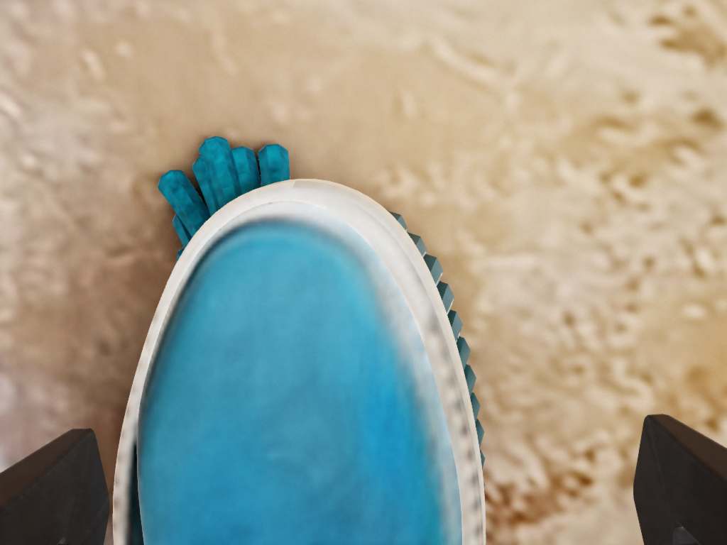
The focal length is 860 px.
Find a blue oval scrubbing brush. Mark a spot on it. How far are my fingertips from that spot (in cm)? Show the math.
Where the fingertips would meet: at (369, 458), depth ≈ 11.6 cm
Blue oval scrubbing brush: at (292, 288), depth ≈ 13.2 cm
Ahead = object depth - fingertip depth = 13.2 - 11.6 = 1.6 cm
Right of the fingertips ≈ -1.2 cm
Down from the fingertips ≈ -2.3 cm
Total distance = √(ahead² + right² + down²) = √(1.6² + (-1.2)² + (-2.3)²) = 3.0 cm
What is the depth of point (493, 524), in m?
0.193
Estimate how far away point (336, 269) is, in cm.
13.2
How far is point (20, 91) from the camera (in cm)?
16.2
